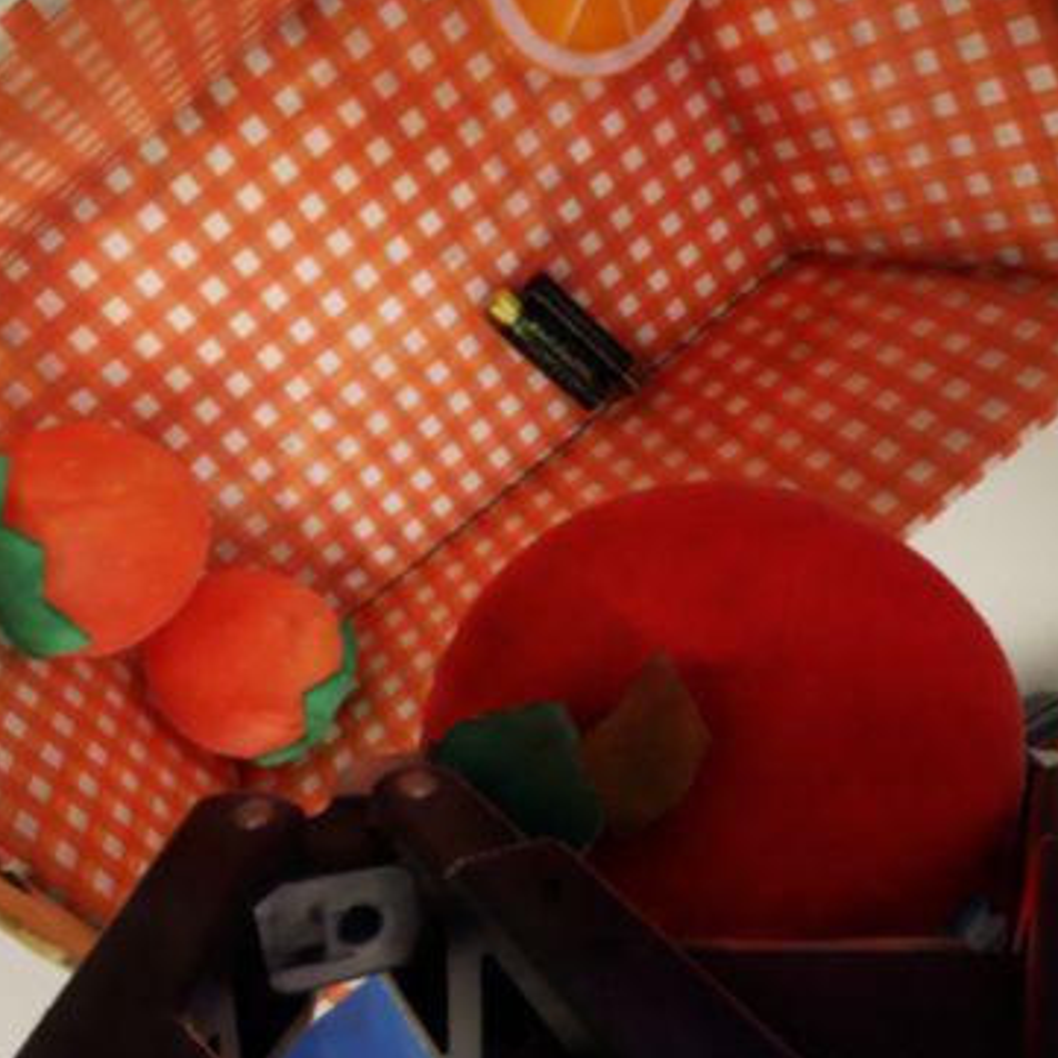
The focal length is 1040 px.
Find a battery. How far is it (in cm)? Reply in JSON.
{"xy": [602, 356], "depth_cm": 28.6}
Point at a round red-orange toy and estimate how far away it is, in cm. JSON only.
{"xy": [104, 508], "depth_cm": 21.9}
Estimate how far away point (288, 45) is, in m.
0.245
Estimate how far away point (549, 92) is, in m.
0.266
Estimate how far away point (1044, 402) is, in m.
0.227
